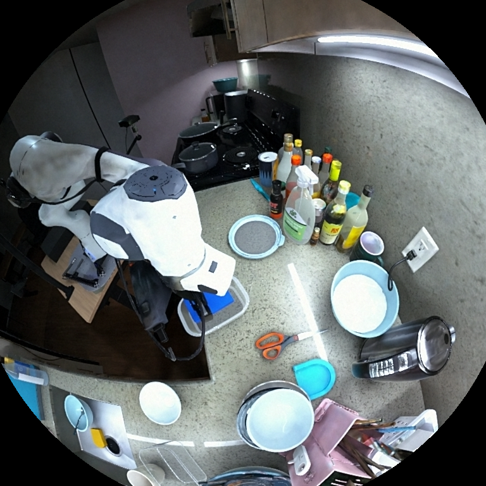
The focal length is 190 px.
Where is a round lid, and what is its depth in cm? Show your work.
Pixel: (261, 232)
Edges: (232, 248), (278, 225)
Apparent span = sqrt((278 - 232)^2 + (248 - 225)^2) = 51 px
Real span: about 19.0 cm
Distance from the camera = focal length * real span / apparent span = 190 * 19.0 / 51 = 70.8 cm
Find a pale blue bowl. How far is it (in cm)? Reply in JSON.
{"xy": [291, 424], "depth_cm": 26.9}
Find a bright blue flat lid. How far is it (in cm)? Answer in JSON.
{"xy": [315, 379], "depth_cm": 37.3}
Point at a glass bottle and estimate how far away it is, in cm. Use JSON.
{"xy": [353, 226], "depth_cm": 46.4}
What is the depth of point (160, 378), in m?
1.069
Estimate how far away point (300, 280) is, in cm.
55.1
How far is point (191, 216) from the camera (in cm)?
20.2
